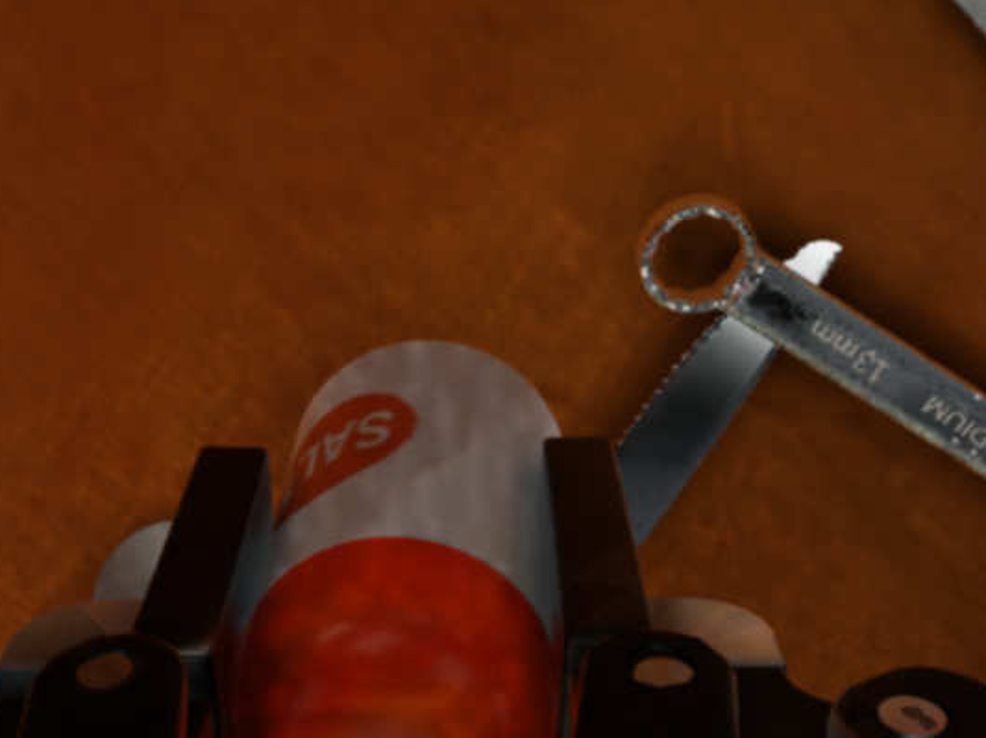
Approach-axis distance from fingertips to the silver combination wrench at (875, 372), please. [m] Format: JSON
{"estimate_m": 0.065}
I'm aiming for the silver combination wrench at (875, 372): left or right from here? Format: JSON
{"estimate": "right"}
